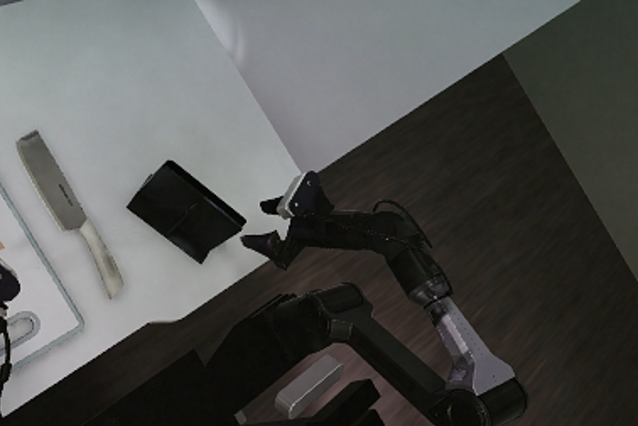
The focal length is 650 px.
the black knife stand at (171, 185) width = 16.2 centimetres
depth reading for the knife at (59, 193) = 101.2 centimetres
